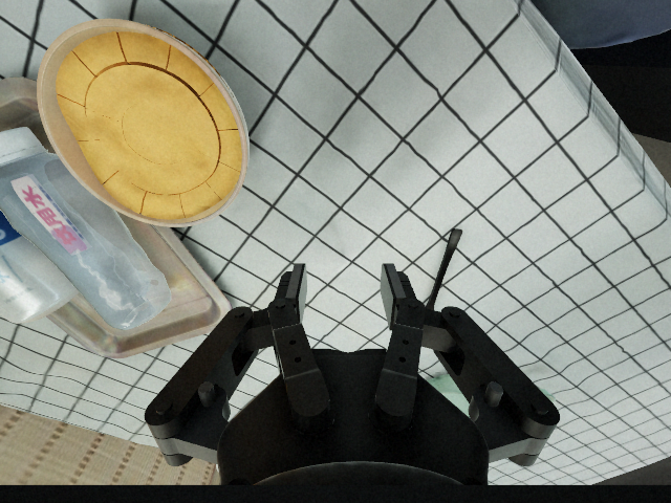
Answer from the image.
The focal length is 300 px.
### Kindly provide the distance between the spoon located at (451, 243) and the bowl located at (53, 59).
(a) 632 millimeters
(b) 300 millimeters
(b)

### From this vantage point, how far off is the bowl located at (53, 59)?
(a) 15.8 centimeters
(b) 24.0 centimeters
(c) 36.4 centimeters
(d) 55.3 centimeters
(a)

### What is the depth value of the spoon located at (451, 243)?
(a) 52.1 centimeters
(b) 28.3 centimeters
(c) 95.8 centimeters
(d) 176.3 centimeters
(b)

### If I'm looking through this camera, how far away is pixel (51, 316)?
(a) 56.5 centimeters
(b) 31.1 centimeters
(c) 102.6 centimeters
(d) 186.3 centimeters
(b)

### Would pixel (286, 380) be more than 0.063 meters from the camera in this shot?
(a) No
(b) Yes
(b)

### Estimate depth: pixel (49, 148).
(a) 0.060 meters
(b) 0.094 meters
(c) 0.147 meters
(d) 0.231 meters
(d)

